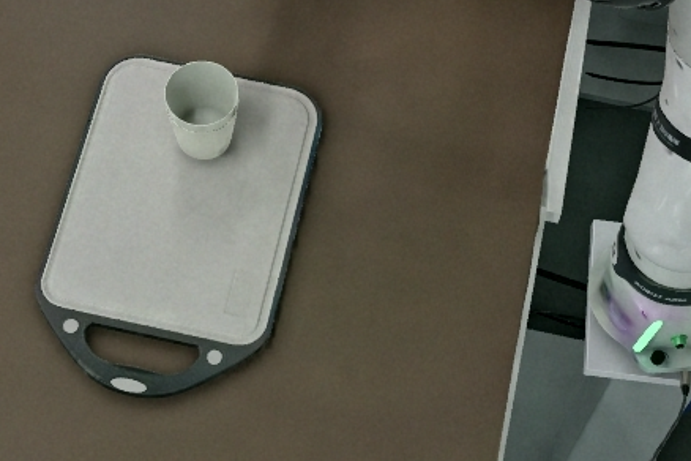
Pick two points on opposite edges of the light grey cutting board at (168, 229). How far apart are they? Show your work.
True size ~ 24.7 cm
Opposite edges: (61, 203), (288, 260)
Size in the image = sqrt((288 - 61)**2 + (260 - 203)**2) = 234 px
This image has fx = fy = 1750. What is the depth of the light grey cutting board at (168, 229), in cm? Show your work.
Depth = focal length * true size / size in the image = 1750 * 24.7 / 234 = 184.7 cm
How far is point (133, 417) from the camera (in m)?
1.753
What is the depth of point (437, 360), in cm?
179.1
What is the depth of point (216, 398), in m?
1.765
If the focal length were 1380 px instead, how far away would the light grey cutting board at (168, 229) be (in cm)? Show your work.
Depth = focal length * true size / size in the image = 1380 * 24.7 / 234 = 145.7 cm
